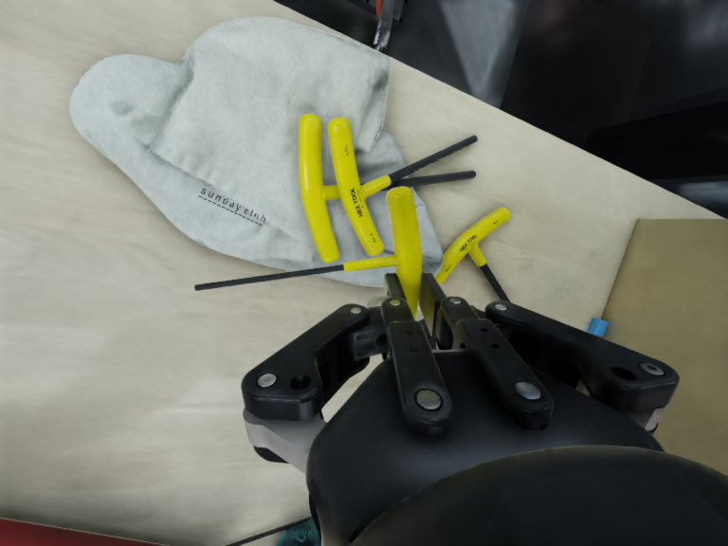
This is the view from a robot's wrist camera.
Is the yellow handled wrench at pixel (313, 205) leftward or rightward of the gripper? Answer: left
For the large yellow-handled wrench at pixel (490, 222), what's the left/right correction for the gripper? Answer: right: 13.7 cm
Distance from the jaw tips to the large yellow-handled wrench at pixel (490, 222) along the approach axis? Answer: roughly 17.9 cm
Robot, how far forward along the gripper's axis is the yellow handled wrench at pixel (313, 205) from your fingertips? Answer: roughly 10.8 cm
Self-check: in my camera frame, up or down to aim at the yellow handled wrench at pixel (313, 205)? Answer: up
